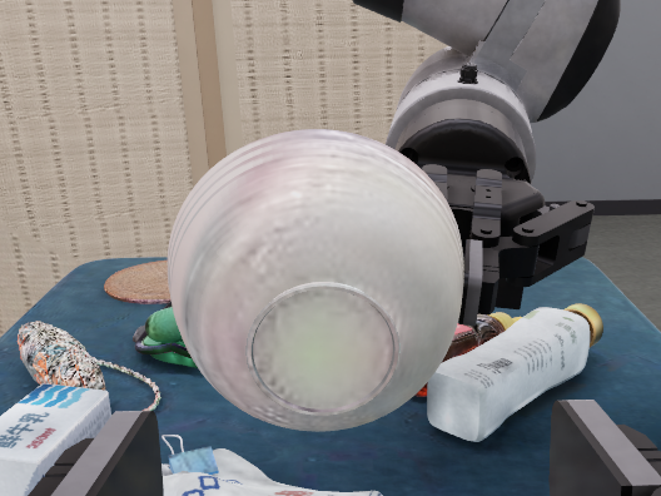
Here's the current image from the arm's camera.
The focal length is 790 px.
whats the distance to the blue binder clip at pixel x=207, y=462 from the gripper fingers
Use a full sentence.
The Euclidean distance from the gripper fingertips to the blue binder clip at pixel x=207, y=462 is 40.5 centimeters.
